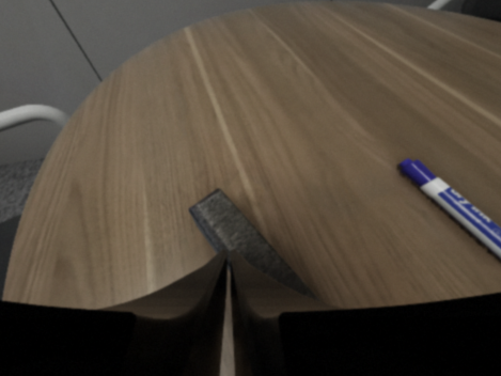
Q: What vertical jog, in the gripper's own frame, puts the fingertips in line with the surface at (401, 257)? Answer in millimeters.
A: 55 millimeters down.
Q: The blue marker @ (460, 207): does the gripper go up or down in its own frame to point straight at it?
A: Down.
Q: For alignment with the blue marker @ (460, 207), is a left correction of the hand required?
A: No.
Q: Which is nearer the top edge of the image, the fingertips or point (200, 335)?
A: The fingertips.
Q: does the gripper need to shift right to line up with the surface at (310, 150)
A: Yes.
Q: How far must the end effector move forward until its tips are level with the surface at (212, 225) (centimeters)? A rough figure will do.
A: Roughly 3 centimeters.
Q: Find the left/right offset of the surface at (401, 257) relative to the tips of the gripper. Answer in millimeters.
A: 147 millimeters right.
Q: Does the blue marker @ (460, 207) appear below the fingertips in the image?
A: No.
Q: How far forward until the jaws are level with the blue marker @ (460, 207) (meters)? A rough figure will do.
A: Roughly 0.07 meters.
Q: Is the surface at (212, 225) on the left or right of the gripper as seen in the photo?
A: Left.
